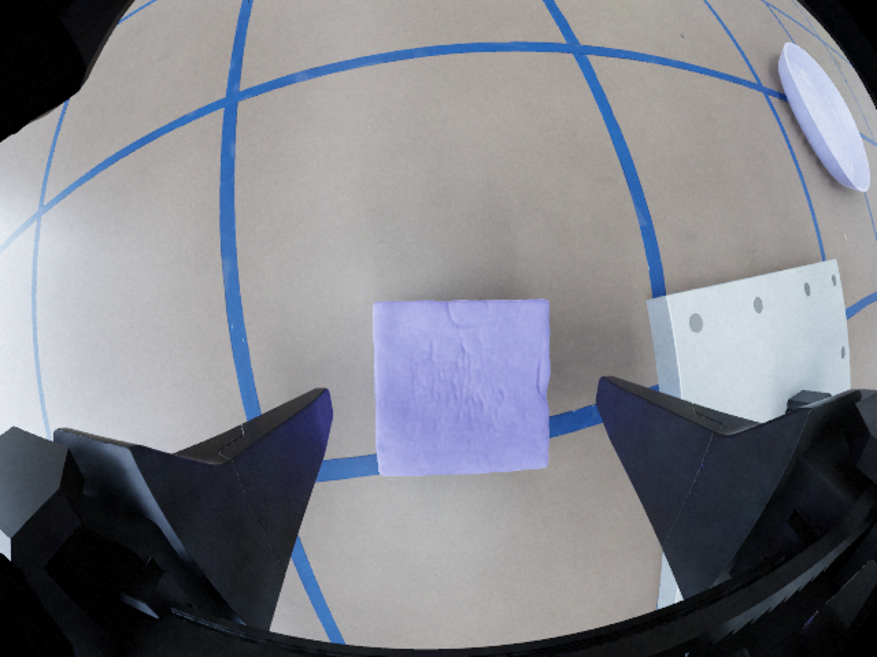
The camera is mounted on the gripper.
distance from fingertips to the point at (707, 363) (inches): 6.0
L/R of the point at (292, 164) w.r.t. gripper: left
viewer distance to the point at (292, 164) (inches): 7.0
fingertip distance (the purple block) (inches): 0.4
the point at (636, 355) left/right from fingers (inches): 4.1 right
forward reach from the jaw tips to the point at (636, 355) (inches): 2.7
